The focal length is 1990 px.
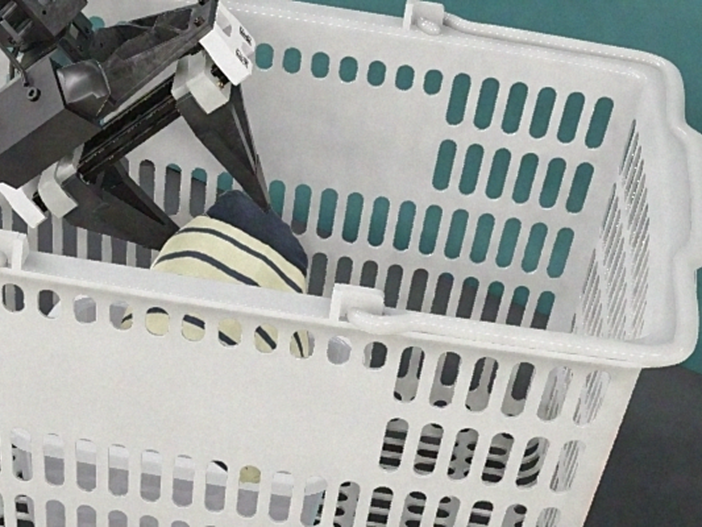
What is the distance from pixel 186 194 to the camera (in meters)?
1.182

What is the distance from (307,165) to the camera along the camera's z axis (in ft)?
3.828

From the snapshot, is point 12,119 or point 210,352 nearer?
point 210,352

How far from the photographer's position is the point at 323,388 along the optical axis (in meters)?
0.893

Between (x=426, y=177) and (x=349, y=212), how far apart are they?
25.5 cm

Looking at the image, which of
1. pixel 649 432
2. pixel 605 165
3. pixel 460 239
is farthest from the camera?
pixel 460 239

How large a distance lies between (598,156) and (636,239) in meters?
0.111

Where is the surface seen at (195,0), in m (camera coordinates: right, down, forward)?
(-0.088, -0.150, 1.134)

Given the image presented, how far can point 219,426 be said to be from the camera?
0.914 metres

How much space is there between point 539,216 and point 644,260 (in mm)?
178

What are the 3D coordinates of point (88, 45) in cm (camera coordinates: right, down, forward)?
(-13.6, -11.3, 103.6)

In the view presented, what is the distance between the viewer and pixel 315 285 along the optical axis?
136.3 centimetres

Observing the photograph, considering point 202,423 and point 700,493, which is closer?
point 202,423

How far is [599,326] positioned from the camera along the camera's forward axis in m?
1.084

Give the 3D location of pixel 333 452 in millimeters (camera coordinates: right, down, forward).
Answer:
(-8, 87, 914)

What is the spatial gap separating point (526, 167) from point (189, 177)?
0.272 metres

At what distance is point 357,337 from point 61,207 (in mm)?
250

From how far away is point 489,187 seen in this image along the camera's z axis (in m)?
1.361

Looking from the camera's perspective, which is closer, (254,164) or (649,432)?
(254,164)

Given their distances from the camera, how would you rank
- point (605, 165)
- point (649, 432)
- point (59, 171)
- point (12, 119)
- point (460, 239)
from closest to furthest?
point (12, 119), point (59, 171), point (605, 165), point (649, 432), point (460, 239)

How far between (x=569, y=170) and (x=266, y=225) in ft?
0.582

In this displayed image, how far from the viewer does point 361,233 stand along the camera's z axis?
1.180 m

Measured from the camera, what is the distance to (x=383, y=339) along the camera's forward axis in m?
0.874
